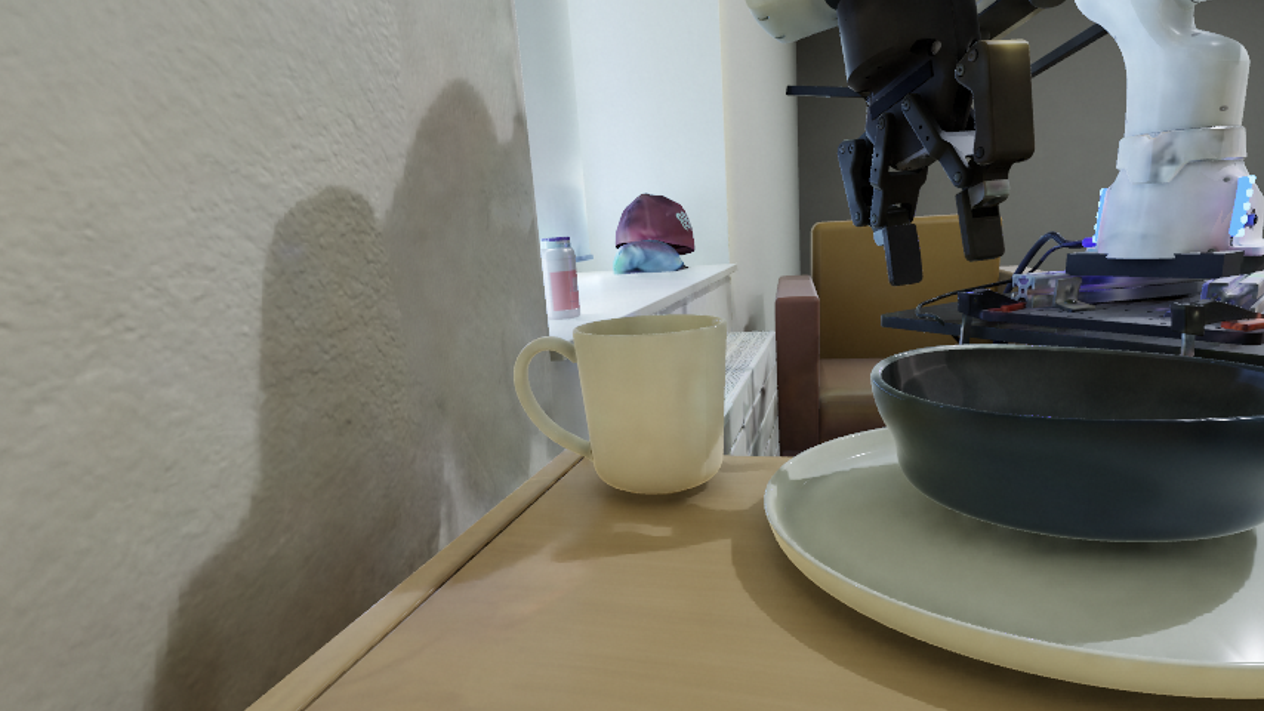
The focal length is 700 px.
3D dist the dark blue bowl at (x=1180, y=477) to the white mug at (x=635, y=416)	9.5in
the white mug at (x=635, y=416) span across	4.8in
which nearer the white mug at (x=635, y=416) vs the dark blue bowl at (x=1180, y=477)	the dark blue bowl
